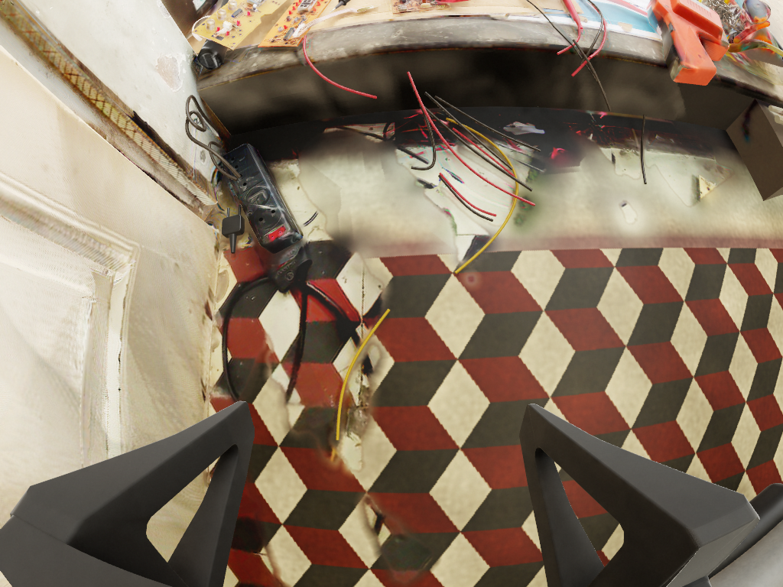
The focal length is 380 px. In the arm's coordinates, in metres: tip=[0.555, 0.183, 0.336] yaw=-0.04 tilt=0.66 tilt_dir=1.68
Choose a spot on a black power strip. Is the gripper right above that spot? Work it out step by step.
Black power strip: at (251, 194)
Going straight down, the gripper lands at: (420, 398)
Error right in the image ≈ -0.225 m
Error up in the image ≈ 0.260 m
Image right, in the arm's axes = (cos(yaw), sin(yaw)) = (cos(-0.04), sin(-0.04)) = (0.999, -0.040)
Image up, in the arm's axes = (-sin(yaw), cos(yaw)) = (0.040, 0.999)
Move = error right × image right + error up × image up = -0.225 × (0.999, -0.040) + 0.260 × (0.040, 0.999) = (-0.214, 0.269) m
Target = tip + move = (0.555, 0.183) + (-0.214, 0.269) = (0.341, 0.452) m
Distance to move = √((-0.214)² + 0.269²) = 0.344 m
Lined up (within 0.02 m)? 0.344 ≥ 0.02, so no
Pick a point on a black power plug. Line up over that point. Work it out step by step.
Black power plug: at (235, 224)
Going straight down, the gripper lands at: (420, 398)
Error right in the image ≈ -0.249 m
Error up in the image ≈ 0.223 m
Image right, in the arm's axes = (cos(yaw), sin(yaw)) = (cos(-0.04), sin(-0.04)) = (0.999, -0.040)
Image up, in the arm's axes = (-sin(yaw), cos(yaw)) = (0.040, 0.999)
Move = error right × image right + error up × image up = -0.249 × (0.999, -0.040) + 0.223 × (0.040, 0.999) = (-0.240, 0.233) m
Target = tip + move = (0.555, 0.183) + (-0.240, 0.233) = (0.315, 0.416) m
Distance to move = √((-0.240)² + 0.233²) = 0.334 m
Lined up before the move (within 0.02 m)? 0.334 ≥ 0.02, so no
